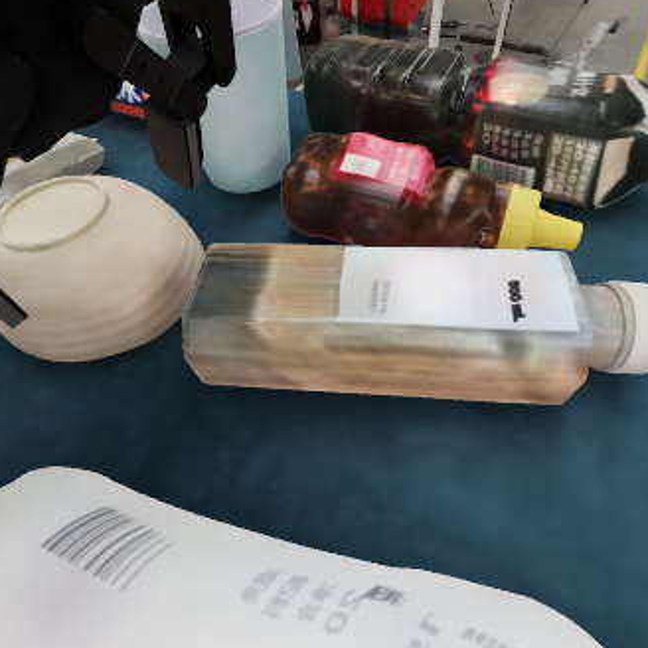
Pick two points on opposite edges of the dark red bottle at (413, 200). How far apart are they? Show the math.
Real span: about 12.4 cm
Edge pixels: (282, 172), (503, 220)
Span in pixels = sqrt((503 - 282)^2 + (220 - 172)^2) = 226 px
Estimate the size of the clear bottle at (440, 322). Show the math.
Real span: about 18.3 cm
Edge pixels: (183, 311), (635, 331)
Span in pixels = sqrt((635 - 183)^2 + (331 - 311)^2) = 452 px
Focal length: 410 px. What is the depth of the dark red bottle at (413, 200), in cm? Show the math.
Distance = focal length * real span / span in pixels = 410 * 12.4 / 226 = 22.5 cm
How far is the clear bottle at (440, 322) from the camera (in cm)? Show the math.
Distance = focal length * real span / span in pixels = 410 * 18.3 / 452 = 16.6 cm
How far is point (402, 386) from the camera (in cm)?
17.2
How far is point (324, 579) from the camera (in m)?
0.110
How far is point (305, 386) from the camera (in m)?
0.180
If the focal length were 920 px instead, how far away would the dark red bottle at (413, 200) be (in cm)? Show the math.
Distance = focal length * real span / span in pixels = 920 * 12.4 / 226 = 50.5 cm
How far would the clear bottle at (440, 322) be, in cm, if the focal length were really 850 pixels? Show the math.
Distance = focal length * real span / span in pixels = 850 * 18.3 / 452 = 34.4 cm
